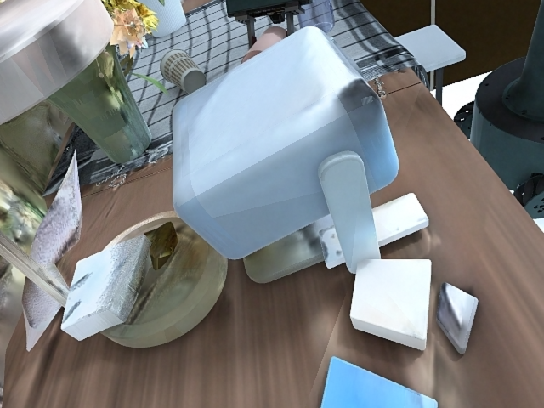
Q: Identify the one closer to the camera: the rounded blue-grey box at pixel [255, 182] or the long white block at pixel [390, 215].
A: rounded blue-grey box
Q: What is the depth value of the brown checked paper cup at pixel [177, 67], in millimetres?
A: 726
Q: The point at [143, 136] vs the small diamond-shaped block at pixel [456, 301], which is nearer the lens?
A: small diamond-shaped block at pixel [456, 301]
Q: How far away does the point at [314, 51] sit from the point where this was shot, in millimetres?
A: 309
Q: Range to the point at [265, 189], in millimetres?
A: 273
Q: I'd like to know the distance between the rounded blue-grey box at pixel [255, 182] and the long white block at pixel [390, 215]. Give it in millimetres.
A: 181
Q: What depth does the camera see the point at [399, 341] at, in millimetres?
A: 312
Q: What's the distance to the point at [288, 46] from the camera position, in millimetres?
A: 338
